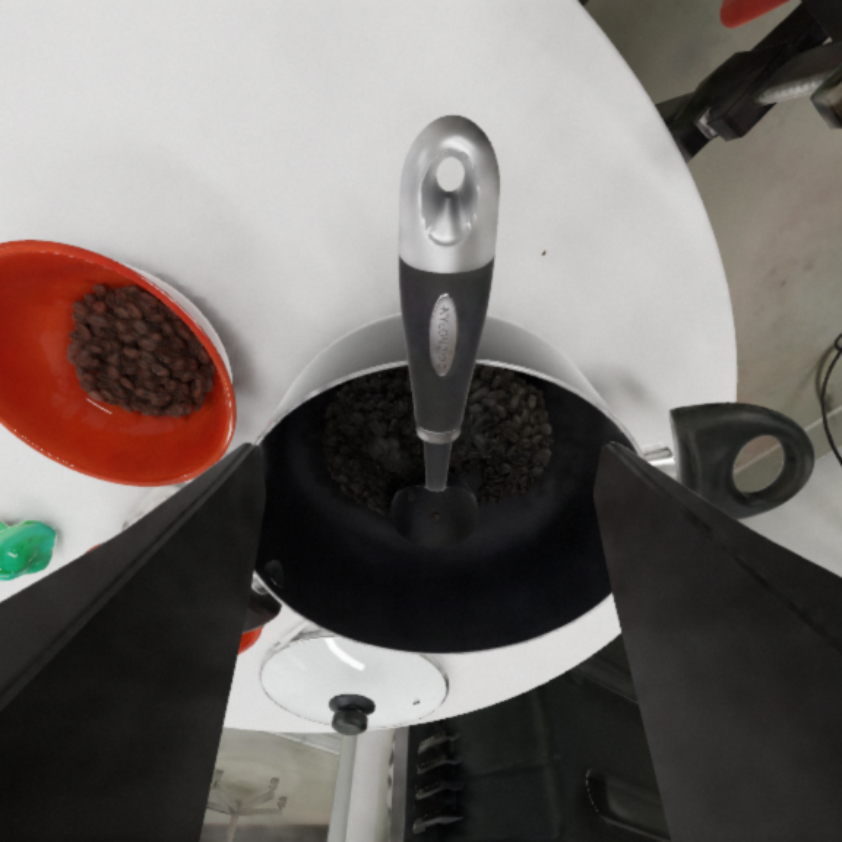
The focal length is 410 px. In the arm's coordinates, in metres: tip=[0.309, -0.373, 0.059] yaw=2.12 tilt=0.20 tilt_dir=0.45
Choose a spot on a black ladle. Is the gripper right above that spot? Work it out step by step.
Black ladle: at (443, 258)
Spot straight below the gripper: (427, 337)
Error right in the image ≈ 0.004 m
Error up in the image ≈ 0.027 m
Image right, in the arm's axes = (cos(yaw), sin(yaw)) = (cos(2.12), sin(2.12)) = (-0.522, 0.853)
Image up, in the arm's axes = (-sin(yaw), cos(yaw)) = (-0.853, -0.522)
Move = error right × image right + error up × image up = 0.004 × (-0.522, 0.853) + 0.027 × (-0.853, -0.522) = (-0.025, -0.011) m
Target = tip + move = (0.309, -0.373) + (-0.025, -0.011) = (0.284, -0.384) m
Length of the move = √((-0.025)² + (-0.011)²) = 0.027 m
Lined up (within 0.02 m)? 0.027 ≥ 0.02, so no
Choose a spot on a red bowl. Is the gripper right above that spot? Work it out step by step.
Red bowl: at (13, 297)
Spot straight below the gripper: (427, 337)
Error right in the image ≈ -0.247 m
Error up in the image ≈ -0.020 m, ignoring height (the point only appears above the landing spot because of the viewpoint)
Image right, in the arm's axes = (cos(yaw), sin(yaw)) = (cos(2.12), sin(2.12)) = (-0.522, 0.853)
Image up, in the arm's axes = (-sin(yaw), cos(yaw)) = (-0.853, -0.522)
Move = error right × image right + error up × image up = -0.247 × (-0.522, 0.853) + (-0.020) × (-0.853, -0.522) = (0.146, -0.200) m
Target = tip + move = (0.309, -0.373) + (0.146, -0.200) = (0.455, -0.573) m
Length of the move = √(0.146² + (-0.200)²) = 0.248 m
Lined up (within 0.02 m)? 0.248 ≥ 0.02, so no
